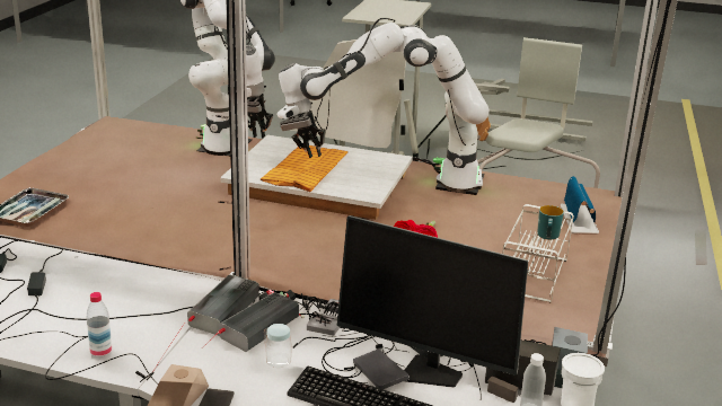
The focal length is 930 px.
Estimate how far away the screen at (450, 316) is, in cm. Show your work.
Actual span ≈ 50.9 cm
Edge pixels: (339, 289), (520, 334)
Span in pixels = √((520 − 339)² + (334 − 289)²) = 187 px
Depth = focal length × actual span ÷ span in pixels = 930 × 50.9 ÷ 187 = 253.1 cm
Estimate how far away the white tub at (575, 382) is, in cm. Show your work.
Actual span ≈ 9.9 cm
Edge pixels: (562, 379), (601, 380)
Span in pixels = √((601 − 562)² + (380 − 379)²) = 39 px
Depth = focal length × actual span ÷ span in pixels = 930 × 9.9 ÷ 39 = 236.1 cm
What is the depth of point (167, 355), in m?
2.66
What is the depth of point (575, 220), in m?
3.50
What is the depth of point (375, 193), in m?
3.49
